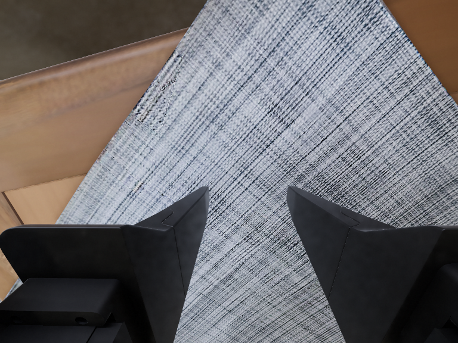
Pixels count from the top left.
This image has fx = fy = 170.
Input: For the TCP to reach the spot at (162, 1), what translation is needed in the TCP frame? Tell me briefly.
Output: 93 mm left, 163 mm up and 159 mm forward to reach the spot at (162, 1).
Input: Tool tip moves 53 mm along its heading. Still short of the spot at (395, 189) afterwards? Yes or no?
Output: no
Input: hmm, the spot at (395, 189)... left of my hand or right? Tell me briefly.
Output: I'm going with right.
Input: Is the spot at (271, 190) less than 70 mm away from the gripper tips or not? Yes or no?
Output: yes
